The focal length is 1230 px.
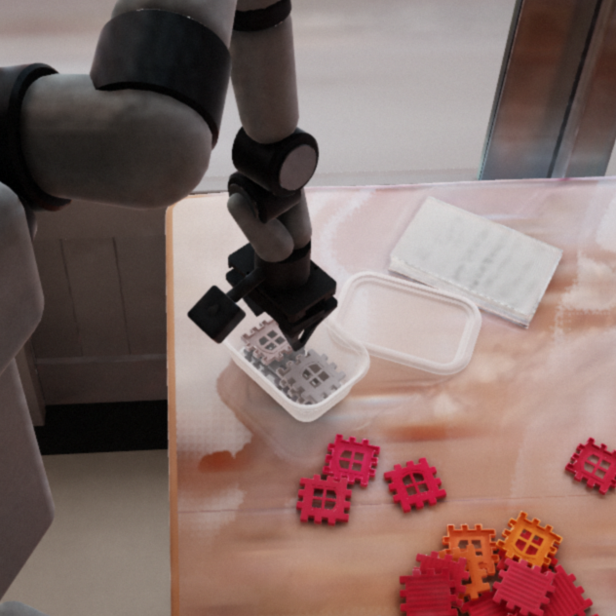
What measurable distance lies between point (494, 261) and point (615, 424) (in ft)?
0.80

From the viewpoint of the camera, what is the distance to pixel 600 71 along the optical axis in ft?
5.29

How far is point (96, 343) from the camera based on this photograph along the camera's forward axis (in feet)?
6.85

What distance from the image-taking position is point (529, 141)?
1.77 metres

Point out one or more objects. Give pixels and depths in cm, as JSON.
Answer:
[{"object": "white paper booklet", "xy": [437, 240], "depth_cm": 146.6}, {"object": "clear plastic lid", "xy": [378, 311], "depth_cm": 141.0}]

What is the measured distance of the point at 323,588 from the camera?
1.20 m

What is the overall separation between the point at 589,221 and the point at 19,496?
0.83 metres

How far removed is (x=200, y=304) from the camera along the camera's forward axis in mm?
1221

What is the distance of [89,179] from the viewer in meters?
0.76

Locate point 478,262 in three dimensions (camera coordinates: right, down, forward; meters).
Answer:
(0.199, -0.053, 1.445)

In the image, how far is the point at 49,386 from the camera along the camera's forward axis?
84.94 inches

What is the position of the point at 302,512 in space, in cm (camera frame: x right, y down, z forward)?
(-0.5, 20.6, 124.1)

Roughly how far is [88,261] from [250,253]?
0.70 m

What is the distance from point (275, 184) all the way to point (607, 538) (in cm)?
49.3

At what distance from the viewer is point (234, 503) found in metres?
1.25

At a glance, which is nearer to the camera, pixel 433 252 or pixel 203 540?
pixel 203 540

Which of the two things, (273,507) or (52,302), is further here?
(52,302)

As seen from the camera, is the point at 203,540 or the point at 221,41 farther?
the point at 203,540
